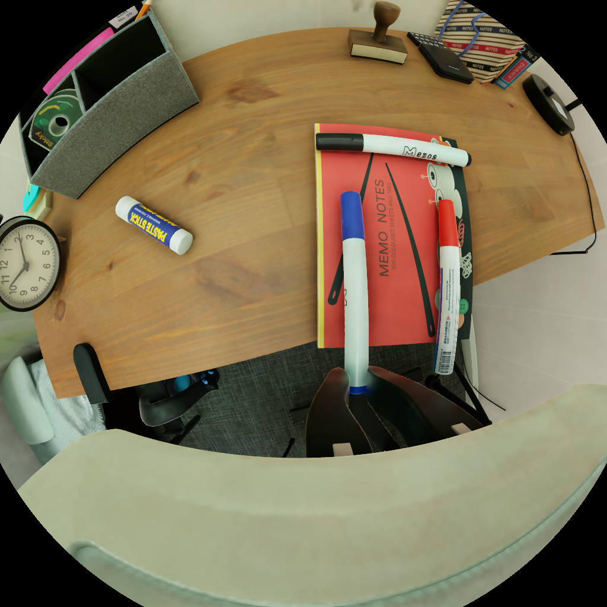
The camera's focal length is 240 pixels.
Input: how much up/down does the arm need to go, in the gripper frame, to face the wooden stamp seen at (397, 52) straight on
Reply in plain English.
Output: Offset is 31.9 cm up.
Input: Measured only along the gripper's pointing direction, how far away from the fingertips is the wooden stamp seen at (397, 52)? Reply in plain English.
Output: That'd be 0.5 cm.
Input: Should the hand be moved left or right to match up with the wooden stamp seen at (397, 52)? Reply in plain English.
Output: Right, as far as I can tell.
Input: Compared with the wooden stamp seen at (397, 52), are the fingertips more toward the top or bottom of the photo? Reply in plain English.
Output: The fingertips are nearer the bottom of the photo than the wooden stamp seen at (397, 52).
